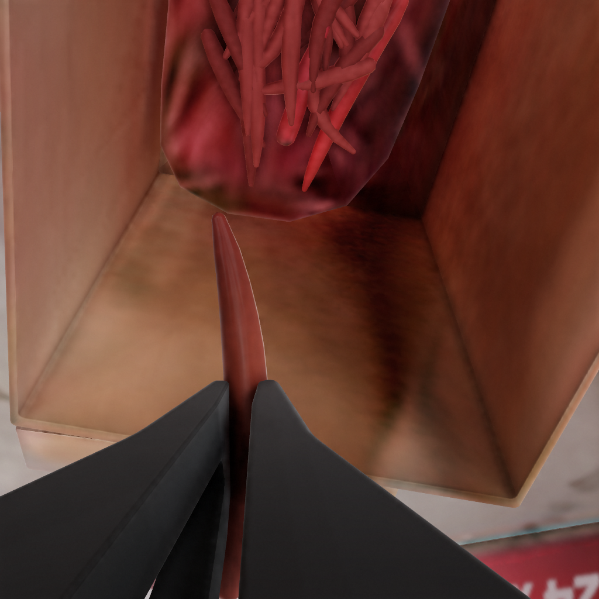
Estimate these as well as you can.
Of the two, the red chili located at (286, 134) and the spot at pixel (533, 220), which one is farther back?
The red chili located at (286, 134).
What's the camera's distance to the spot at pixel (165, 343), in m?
0.263 m.
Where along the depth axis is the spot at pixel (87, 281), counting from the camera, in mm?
277 mm.
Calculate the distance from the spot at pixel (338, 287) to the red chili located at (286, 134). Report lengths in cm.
7.9 cm.
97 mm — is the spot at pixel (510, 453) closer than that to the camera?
No.
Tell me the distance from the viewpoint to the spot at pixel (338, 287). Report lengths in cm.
32.8 cm.
